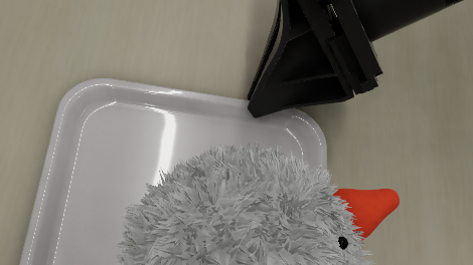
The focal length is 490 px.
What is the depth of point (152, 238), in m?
0.182
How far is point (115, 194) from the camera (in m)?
0.332
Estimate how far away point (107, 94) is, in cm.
35.4
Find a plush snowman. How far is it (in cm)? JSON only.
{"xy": [280, 235], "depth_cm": 17.5}
